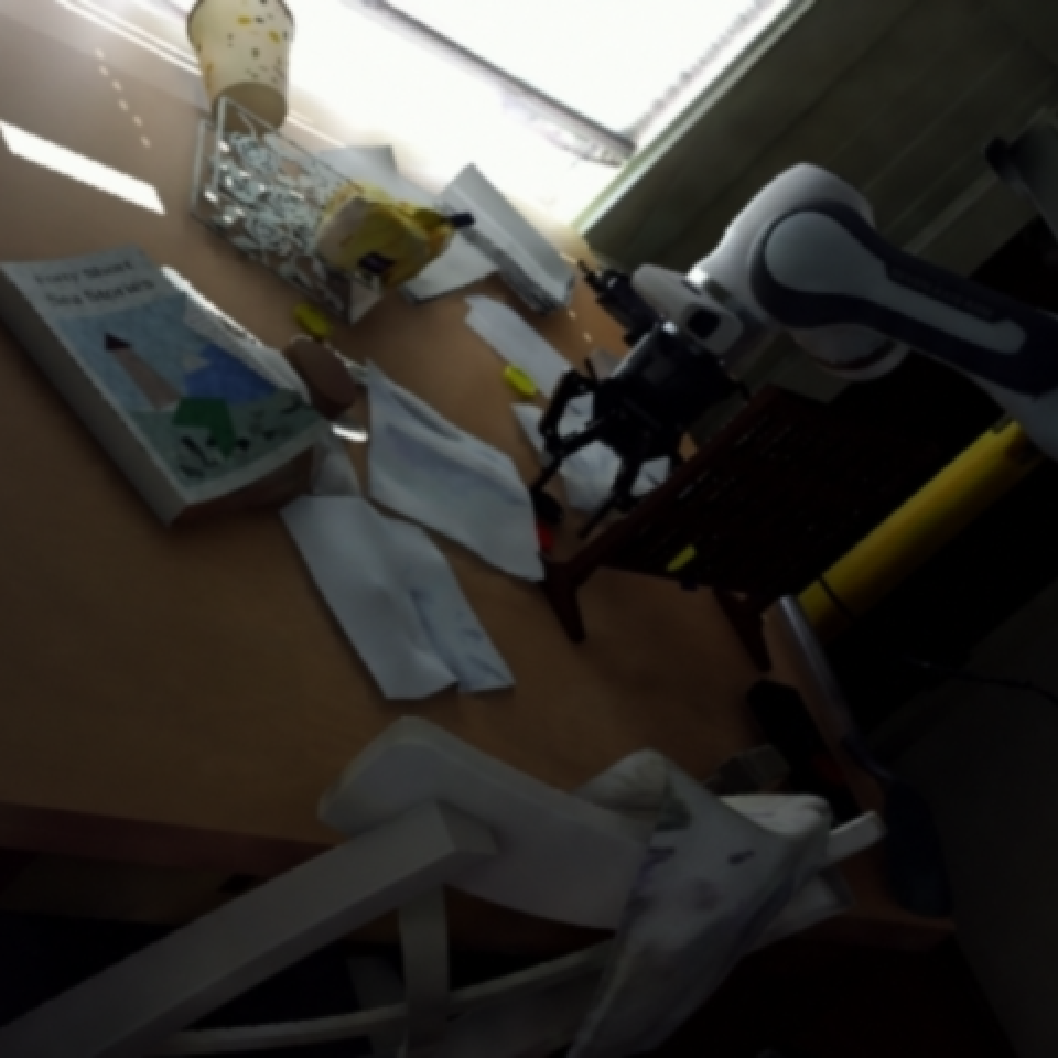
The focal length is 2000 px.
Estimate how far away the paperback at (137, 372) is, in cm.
124.8
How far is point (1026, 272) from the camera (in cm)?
269.5
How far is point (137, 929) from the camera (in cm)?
136.4
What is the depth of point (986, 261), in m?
2.627
